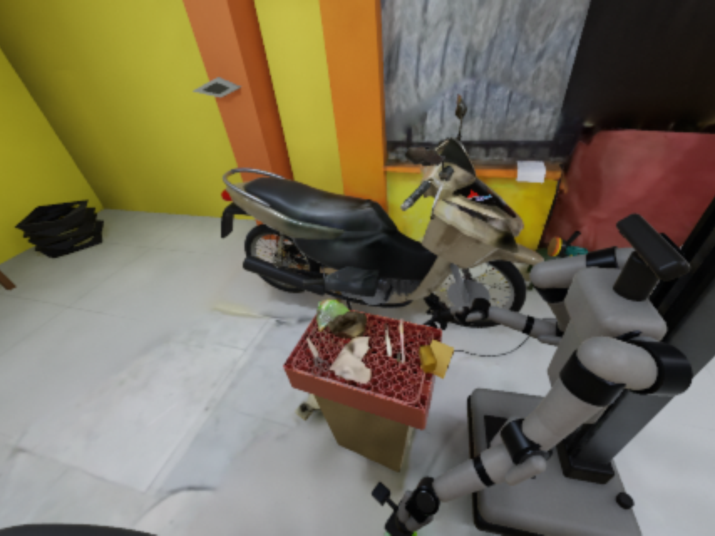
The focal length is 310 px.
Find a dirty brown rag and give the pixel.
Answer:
(355, 329)

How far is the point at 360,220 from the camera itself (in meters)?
1.564

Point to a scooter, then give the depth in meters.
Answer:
(320, 238), 1.632 meters

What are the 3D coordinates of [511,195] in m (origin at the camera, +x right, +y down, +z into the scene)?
(1.047, -0.494, 2.077)

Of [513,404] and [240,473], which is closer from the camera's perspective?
[513,404]

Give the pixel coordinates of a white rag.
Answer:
(350, 365)

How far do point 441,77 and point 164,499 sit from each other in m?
2.522

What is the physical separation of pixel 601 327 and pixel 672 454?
3.889ft

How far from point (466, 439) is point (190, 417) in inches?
52.72

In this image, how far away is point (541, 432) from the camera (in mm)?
622

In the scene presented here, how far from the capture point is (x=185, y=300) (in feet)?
7.550

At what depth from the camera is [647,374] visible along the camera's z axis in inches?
20.36

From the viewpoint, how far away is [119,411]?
163.8 centimetres

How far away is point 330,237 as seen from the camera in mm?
1612

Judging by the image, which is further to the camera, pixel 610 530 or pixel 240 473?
pixel 240 473

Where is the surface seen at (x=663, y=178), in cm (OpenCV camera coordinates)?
(181.0, -52.9, 179.4)

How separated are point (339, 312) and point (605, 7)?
1937 mm

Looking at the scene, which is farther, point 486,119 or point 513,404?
point 486,119

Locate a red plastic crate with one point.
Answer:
(399, 384)

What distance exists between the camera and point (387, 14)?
1.736 m

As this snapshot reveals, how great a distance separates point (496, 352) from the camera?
1.695 meters
